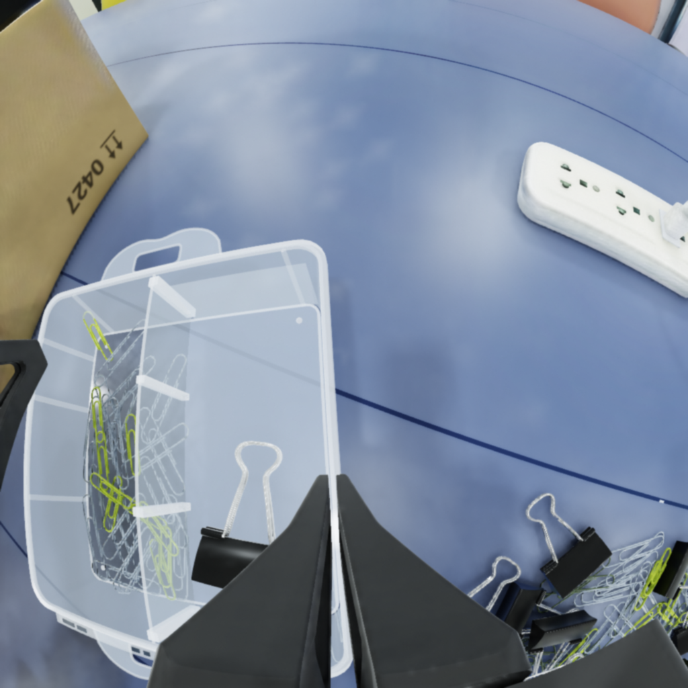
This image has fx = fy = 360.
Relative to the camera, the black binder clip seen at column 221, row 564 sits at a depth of 11.4cm.
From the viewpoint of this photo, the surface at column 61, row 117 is 15.4cm away.
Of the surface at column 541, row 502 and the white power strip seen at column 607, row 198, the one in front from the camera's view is the surface at column 541, row 502.
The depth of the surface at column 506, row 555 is 13.4cm.
